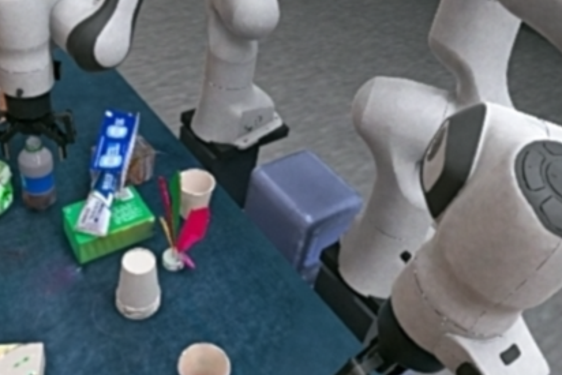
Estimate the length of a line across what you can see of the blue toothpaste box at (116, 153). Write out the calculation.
Physical span ≈ 6.8 cm
Opposite edges: (95, 148), (129, 156)
Span in pixels = √((129 - 95)² + (156 - 148)²) = 35 px
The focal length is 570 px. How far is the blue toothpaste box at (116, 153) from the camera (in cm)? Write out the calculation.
Depth = focal length · physical span / span in pixels = 570 · 6.8 / 35 = 110.7 cm
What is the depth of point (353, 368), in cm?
50.0
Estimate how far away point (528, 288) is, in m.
0.377
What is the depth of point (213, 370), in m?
0.854
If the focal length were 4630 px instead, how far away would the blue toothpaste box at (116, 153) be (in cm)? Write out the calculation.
Depth = focal length · physical span / span in pixels = 4630 · 6.8 / 35 = 899.5 cm
